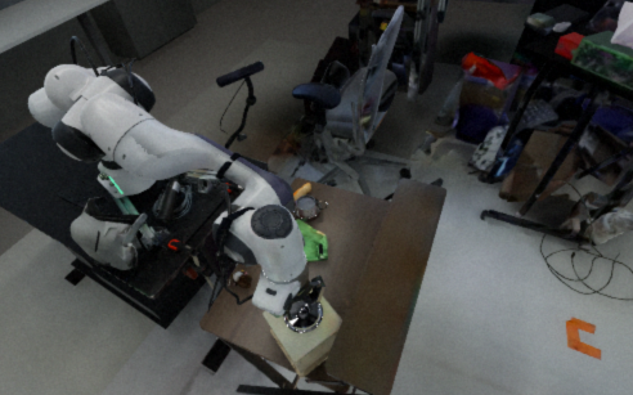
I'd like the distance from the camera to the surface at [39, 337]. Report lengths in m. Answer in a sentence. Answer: The estimated depth of the surface at [39, 337] from the camera is 1.78 m.
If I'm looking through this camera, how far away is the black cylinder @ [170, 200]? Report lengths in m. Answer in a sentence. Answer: The picture puts the black cylinder @ [170, 200] at a depth of 1.15 m.
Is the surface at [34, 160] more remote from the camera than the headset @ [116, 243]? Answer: Yes.
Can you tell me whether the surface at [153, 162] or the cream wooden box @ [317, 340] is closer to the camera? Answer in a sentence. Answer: In the depth comparison of the surface at [153, 162] and the cream wooden box @ [317, 340], the closer one is the surface at [153, 162].
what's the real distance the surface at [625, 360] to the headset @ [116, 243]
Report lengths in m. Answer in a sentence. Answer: The surface at [625, 360] and the headset @ [116, 243] sit about 1.96 m from each other.
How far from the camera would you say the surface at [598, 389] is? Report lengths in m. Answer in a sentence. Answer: The surface at [598, 389] sits 1.39 m from the camera.
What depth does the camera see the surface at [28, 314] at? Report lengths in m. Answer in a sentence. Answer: The distance from the camera to the surface at [28, 314] is 1.87 m.
